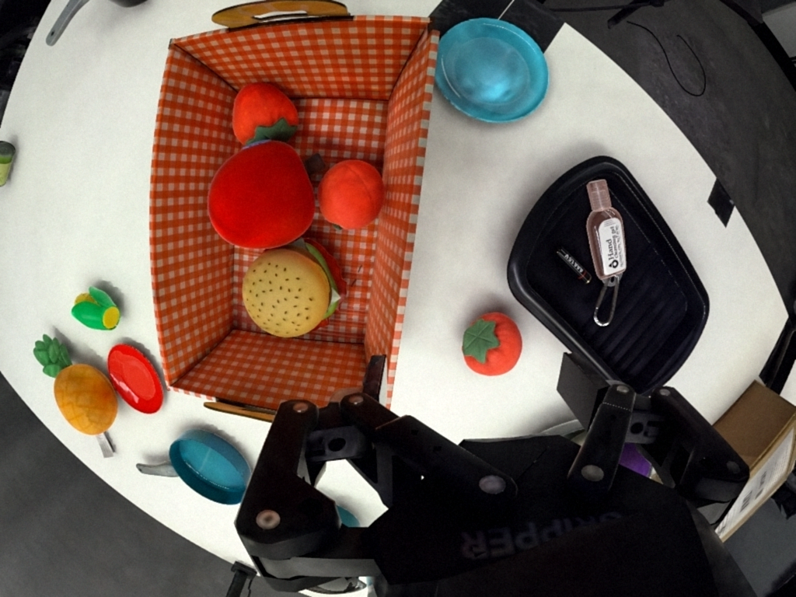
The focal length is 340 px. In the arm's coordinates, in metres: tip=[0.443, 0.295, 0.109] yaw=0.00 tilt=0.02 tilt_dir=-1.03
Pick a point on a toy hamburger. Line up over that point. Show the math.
Toy hamburger: pixel (298, 277)
Where the gripper would land: (444, 291)
Error right in the picture ≈ -0.106 m
Error up in the picture ≈ 0.029 m
Picture right, in the arm's axes = (cos(yaw), sin(yaw)) = (cos(0.00), sin(0.00)) = (1.000, 0.000)
Picture up, in the arm's axes = (-sin(yaw), cos(yaw)) = (0.000, 1.000)
Move = error right * picture right + error up * picture up = -0.106 * (1.000, 0.000) + 0.029 * (0.000, 1.000) = (-0.106, 0.029) m
Goal = tip + move = (0.443, 0.295) + (-0.106, 0.029) = (0.337, 0.324) m
Distance to move = sqrt((-0.106)^2 + 0.029^2) = 0.110 m
Lined up before moving (within 0.02 m)? 0.110 >= 0.02, so no
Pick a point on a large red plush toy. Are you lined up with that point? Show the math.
Large red plush toy: pixel (268, 187)
Where the gripper would land: (444, 291)
Error right in the picture ≈ -0.119 m
Error up in the picture ≈ 0.089 m
Picture right, in the arm's axes = (cos(yaw), sin(yaw)) = (cos(0.00), sin(0.00)) = (1.000, 0.000)
Picture up, in the arm's axes = (-sin(yaw), cos(yaw)) = (0.000, 1.000)
Move = error right * picture right + error up * picture up = -0.119 * (1.000, 0.000) + 0.089 * (0.000, 1.000) = (-0.119, 0.089) m
Goal = tip + move = (0.443, 0.295) + (-0.119, 0.089) = (0.324, 0.384) m
Distance to move = sqrt((-0.119)^2 + 0.089^2) = 0.149 m
Lined up (within 0.02 m)? 0.149 >= 0.02, so no
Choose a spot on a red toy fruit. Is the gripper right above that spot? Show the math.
Red toy fruit: pixel (500, 347)
Where the gripper would land: (444, 291)
Error right in the picture ≈ 0.041 m
Error up in the picture ≈ -0.033 m
Picture right, in the arm's axes = (cos(yaw), sin(yaw)) = (cos(0.00), sin(0.00)) = (1.000, 0.000)
Picture up, in the arm's axes = (-sin(yaw), cos(yaw)) = (0.000, 1.000)
Move = error right * picture right + error up * picture up = 0.041 * (1.000, 0.000) + (-0.033) * (0.000, 1.000) = (0.041, -0.033) m
Goal = tip + move = (0.443, 0.295) + (0.041, -0.033) = (0.484, 0.262) m
Distance to move = sqrt(0.041^2 + (-0.033)^2) = 0.053 m
Lined up (within 0.02 m)? 0.053 >= 0.02, so no
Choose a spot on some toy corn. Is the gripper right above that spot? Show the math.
Toy corn: pixel (96, 308)
Where the gripper would land: (444, 291)
Error right in the picture ≈ -0.370 m
Error up in the picture ≈ -0.009 m
Picture right, in the arm's axes = (cos(yaw), sin(yaw)) = (cos(0.00), sin(0.00)) = (1.000, 0.000)
Picture up, in the arm's axes = (-sin(yaw), cos(yaw)) = (0.000, 1.000)
Move = error right * picture right + error up * picture up = -0.370 * (1.000, 0.000) + (-0.009) * (0.000, 1.000) = (-0.370, -0.009) m
Goal = tip + move = (0.443, 0.295) + (-0.370, -0.009) = (0.073, 0.286) m
Distance to move = sqrt((-0.370)^2 + (-0.009)^2) = 0.370 m
Lined up (within 0.02 m)? 0.370 >= 0.02, so no
